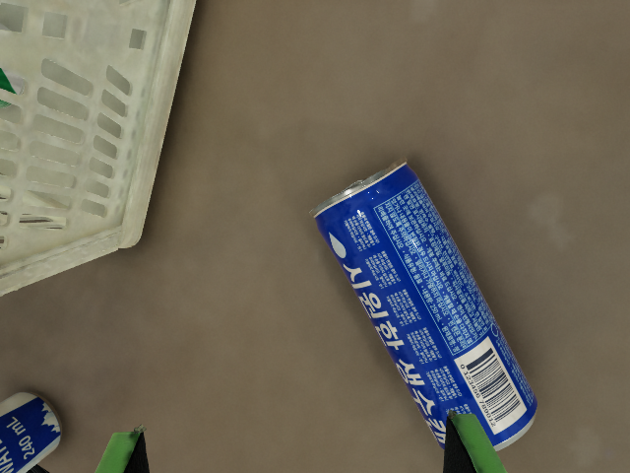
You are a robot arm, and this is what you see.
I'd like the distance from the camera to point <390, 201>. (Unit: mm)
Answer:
Relative to the camera, point <390, 201> sits at a depth of 219 millimetres.
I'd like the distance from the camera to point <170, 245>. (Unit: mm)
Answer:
Relative to the camera, point <170, 245> sits at a depth of 319 millimetres.
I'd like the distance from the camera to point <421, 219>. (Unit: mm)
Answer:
Relative to the camera, point <421, 219> sits at a depth of 223 millimetres.
